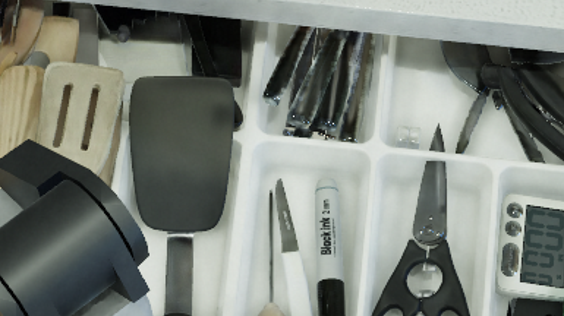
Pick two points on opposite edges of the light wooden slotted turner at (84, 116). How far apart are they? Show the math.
Physical size ≈ 5.7 cm
Endpoints: (41, 105), (115, 124)
Apparent size = √((115 - 41)² + (124 - 105)²) = 76 px
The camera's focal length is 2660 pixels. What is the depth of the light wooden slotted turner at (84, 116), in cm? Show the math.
Depth = focal length · physical size / apparent size = 2660 · 5.7 / 76 = 199.5 cm
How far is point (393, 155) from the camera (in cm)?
199.2
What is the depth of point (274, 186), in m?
2.02
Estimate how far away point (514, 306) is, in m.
1.98
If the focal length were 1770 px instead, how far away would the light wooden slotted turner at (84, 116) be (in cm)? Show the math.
Depth = focal length · physical size / apparent size = 1770 · 5.7 / 76 = 132.8 cm
